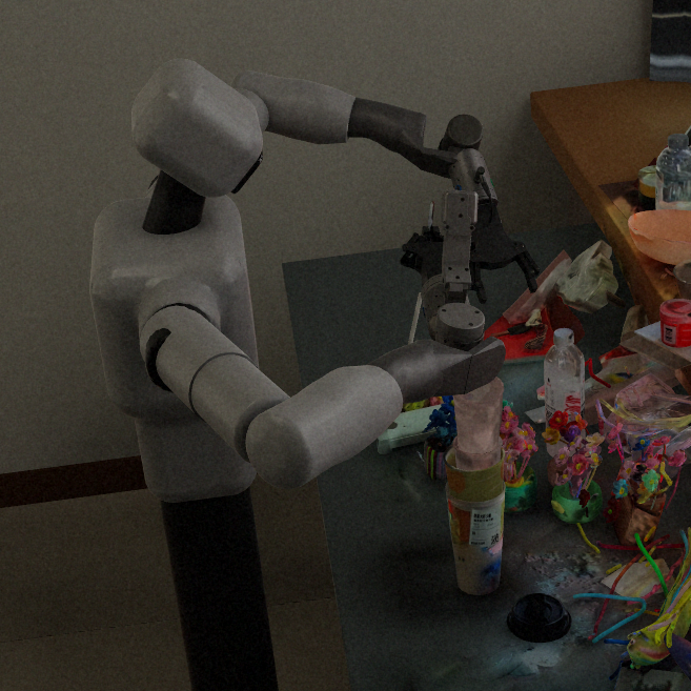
- How far does the camera sit from the surface at column 467, row 283?
- Looks like 2.11 m.
- What distance is the surface at column 331, row 21 from the camera at?
- About 3.74 m.
- Please tell me the depth of the green pot located at column 564, row 502 as seen from the camera.
- That's 2.60 m.
- Looking at this photo, what's the depth of the crumpled plastic bag located at column 563, row 275?
- Around 3.20 m.
- What distance is the surface at column 225, row 377 from the camera at?
- It's 1.92 m away.
